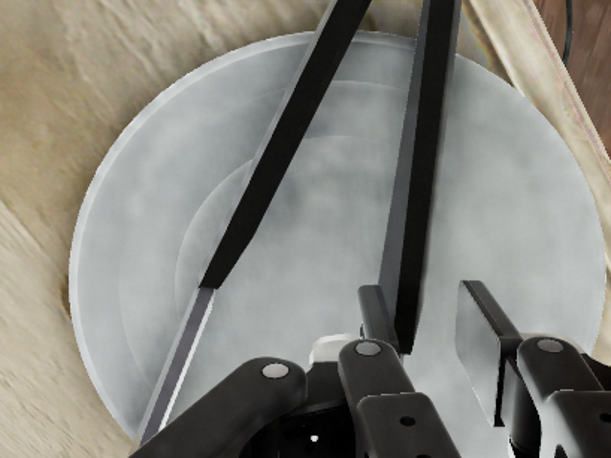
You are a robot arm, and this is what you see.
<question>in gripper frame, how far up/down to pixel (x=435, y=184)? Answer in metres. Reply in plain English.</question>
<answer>The up/down move of the end effector in its own frame that lines it up with pixel (x=435, y=184) is 0.035 metres up.</answer>
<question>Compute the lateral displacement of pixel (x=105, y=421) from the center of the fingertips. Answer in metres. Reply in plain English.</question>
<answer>Lining my fingers up with pixel (x=105, y=421) takes a sideways move of 0.105 metres left.</answer>
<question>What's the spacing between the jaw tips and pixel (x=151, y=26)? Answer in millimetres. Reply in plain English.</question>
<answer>Measured from the fingertips, pixel (x=151, y=26) is 115 millimetres away.</answer>
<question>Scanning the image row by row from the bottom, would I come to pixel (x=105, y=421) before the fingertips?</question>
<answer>Yep.</answer>
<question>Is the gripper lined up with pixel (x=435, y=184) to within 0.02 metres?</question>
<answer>Nope</answer>
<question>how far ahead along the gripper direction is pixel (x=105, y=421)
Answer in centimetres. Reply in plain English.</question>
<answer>The fingertips would come level with pixel (x=105, y=421) after a forward move of 4.2 centimetres.</answer>
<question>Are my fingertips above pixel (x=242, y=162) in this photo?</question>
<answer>Nope.</answer>
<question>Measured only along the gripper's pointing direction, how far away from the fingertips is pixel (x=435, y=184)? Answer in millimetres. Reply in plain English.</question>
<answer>Projected onto the approach axis, the distance from the fingertips to pixel (x=435, y=184) comes to 7 millimetres.</answer>
